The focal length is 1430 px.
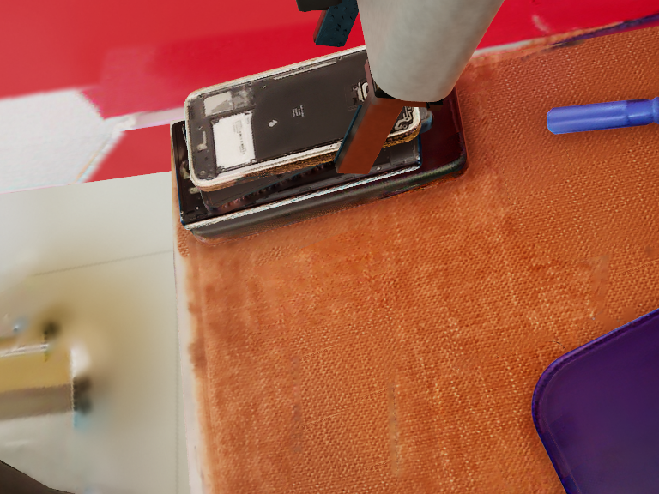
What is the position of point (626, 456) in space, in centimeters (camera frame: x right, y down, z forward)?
(15.4, 10.8, 73.8)

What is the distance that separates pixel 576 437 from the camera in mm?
750

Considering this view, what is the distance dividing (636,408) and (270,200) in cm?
24.8

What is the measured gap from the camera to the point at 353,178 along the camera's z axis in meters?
0.842

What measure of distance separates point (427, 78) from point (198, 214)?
21.1cm

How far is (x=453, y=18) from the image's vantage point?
0.664 metres

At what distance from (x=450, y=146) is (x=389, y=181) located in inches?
1.64

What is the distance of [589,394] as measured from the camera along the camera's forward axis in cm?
75.9

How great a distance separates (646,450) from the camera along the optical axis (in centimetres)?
73.7

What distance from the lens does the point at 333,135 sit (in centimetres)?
83.9

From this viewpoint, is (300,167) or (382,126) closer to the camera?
(382,126)

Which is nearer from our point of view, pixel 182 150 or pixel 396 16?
pixel 396 16

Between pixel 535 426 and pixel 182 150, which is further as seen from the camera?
pixel 182 150

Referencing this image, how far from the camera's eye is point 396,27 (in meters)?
0.686

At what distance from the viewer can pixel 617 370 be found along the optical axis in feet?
2.498

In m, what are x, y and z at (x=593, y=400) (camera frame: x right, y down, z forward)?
(0.140, 0.081, 0.757)

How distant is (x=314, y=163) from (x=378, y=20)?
14.8 cm
